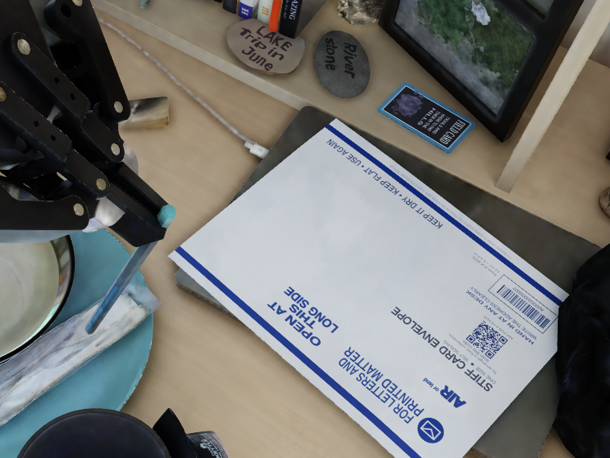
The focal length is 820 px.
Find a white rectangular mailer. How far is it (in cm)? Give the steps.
Pixel: (379, 286)
Endpoints: (260, 179), (511, 402)
Apparent size = sqrt((511 - 260)^2 + (402 - 179)^2) = 336 px
Physical size ≈ 31.6 cm
Distance from the camera = focal length * physical size / apparent size = 820 * 31.6 / 336 = 77.1 cm
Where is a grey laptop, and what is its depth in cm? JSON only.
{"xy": [562, 257], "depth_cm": 78.8}
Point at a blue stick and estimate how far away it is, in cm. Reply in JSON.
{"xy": [140, 251], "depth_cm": 40.2}
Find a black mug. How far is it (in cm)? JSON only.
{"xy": [102, 455], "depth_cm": 60.3}
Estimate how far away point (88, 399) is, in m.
0.710
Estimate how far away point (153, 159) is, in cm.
84.1
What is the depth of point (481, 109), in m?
0.844
